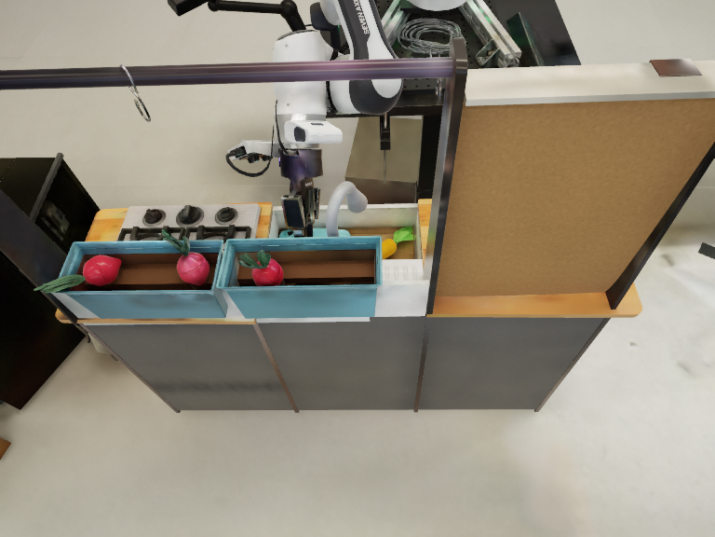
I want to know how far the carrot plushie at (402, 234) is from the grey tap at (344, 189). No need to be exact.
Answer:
I'd say 1 ft.
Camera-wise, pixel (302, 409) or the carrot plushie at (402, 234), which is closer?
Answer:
The carrot plushie at (402, 234) is nearer the lens.
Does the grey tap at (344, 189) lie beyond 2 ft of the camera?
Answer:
yes
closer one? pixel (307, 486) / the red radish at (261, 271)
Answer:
That would be the red radish at (261, 271).
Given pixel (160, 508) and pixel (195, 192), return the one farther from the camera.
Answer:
Pixel (195, 192) is more distant.
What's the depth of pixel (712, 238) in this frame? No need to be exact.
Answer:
It's 6 ft away.
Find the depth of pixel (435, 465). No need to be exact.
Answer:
About 4 ft from the camera.
